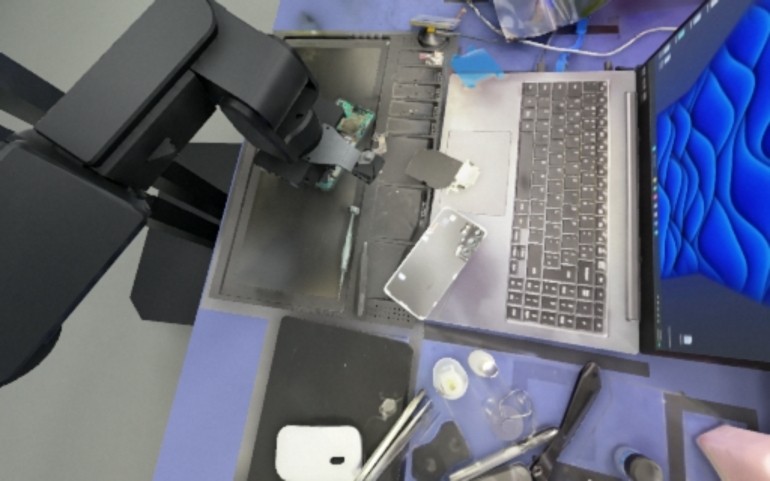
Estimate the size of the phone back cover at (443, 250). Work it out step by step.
Physical size ≈ 14.3 cm
Opposite edges: (402, 306), (468, 217)
Apparent size = √((468 − 402)² + (306 − 217)²) = 111 px
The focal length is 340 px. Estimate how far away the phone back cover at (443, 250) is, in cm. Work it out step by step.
Distance from the camera = focal length × physical size / apparent size = 340 × 14.3 / 111 = 43.8 cm
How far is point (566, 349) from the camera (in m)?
0.403
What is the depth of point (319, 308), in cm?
44.5
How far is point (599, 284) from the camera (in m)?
0.388
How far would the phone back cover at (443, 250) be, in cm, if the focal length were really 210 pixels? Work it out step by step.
Distance from the camera = focal length × physical size / apparent size = 210 × 14.3 / 111 = 27.1 cm
